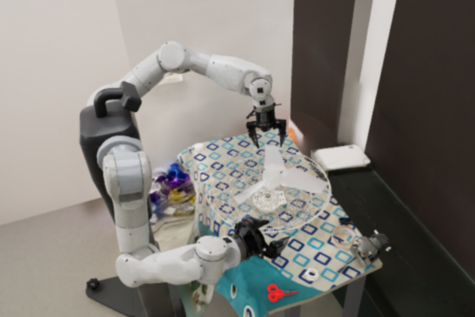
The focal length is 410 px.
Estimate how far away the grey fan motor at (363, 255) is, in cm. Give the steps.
True span ~ 8.7 cm
Opposite edges: (350, 246), (373, 262)
Apparent span = sqrt((373 - 350)**2 + (262 - 246)**2) = 28 px
Depth = focal length * true span / apparent span = 410 * 8.7 / 28 = 127.4 cm
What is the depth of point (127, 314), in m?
2.07
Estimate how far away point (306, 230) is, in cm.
150.9
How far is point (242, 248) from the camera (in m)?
1.04
